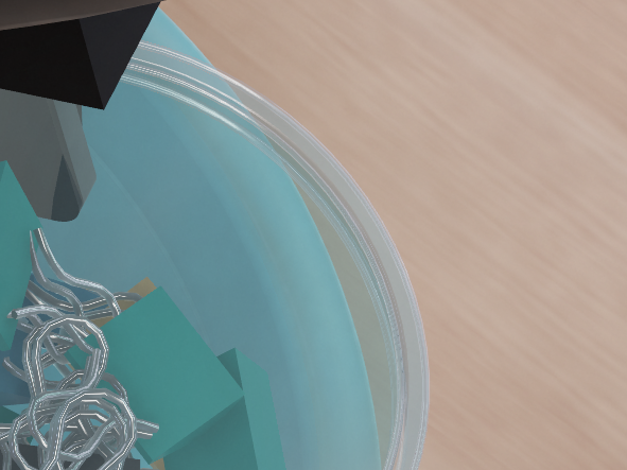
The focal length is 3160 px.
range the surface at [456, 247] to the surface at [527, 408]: 4 centimetres
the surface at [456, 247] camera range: 64 centimetres
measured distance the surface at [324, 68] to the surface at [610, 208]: 7 centimetres
